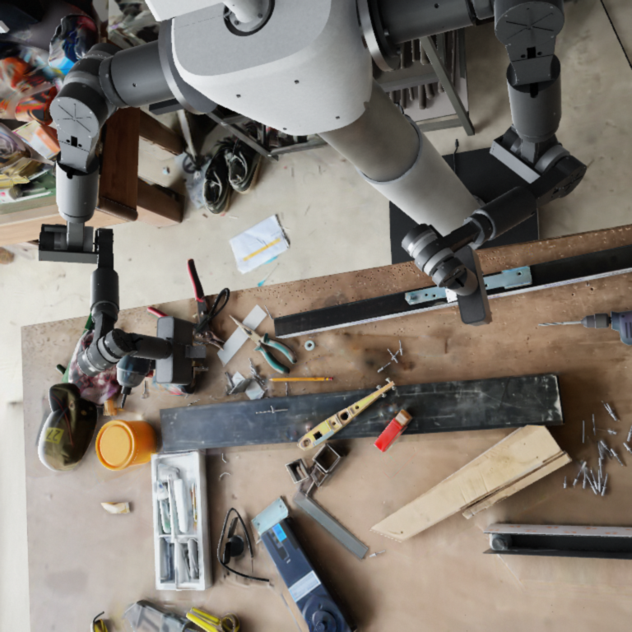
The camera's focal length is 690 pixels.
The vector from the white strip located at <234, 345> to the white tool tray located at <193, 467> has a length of 0.3 meters.
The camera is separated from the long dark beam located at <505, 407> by 1.4 meters.
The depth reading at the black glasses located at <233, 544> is 1.7 meters.
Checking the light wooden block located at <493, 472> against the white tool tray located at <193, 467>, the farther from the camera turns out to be the white tool tray.
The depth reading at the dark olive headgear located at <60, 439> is 1.8 meters.
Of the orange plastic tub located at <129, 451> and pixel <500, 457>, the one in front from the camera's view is pixel <500, 457>.
